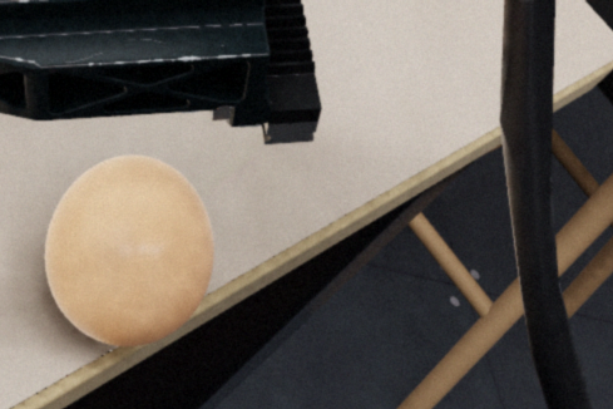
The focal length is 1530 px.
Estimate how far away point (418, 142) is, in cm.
49.6
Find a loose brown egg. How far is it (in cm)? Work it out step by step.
Location: (149, 228)
Edge pixels: (129, 155), (129, 345)
Size in pixels = 345 − 155 = 190 px
True size ≈ 4.5 cm
Distance = focal length × true size ÷ size in pixels = 1530 × 4.5 ÷ 190 = 36.2 cm
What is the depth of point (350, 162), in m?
0.468
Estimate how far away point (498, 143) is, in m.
0.552
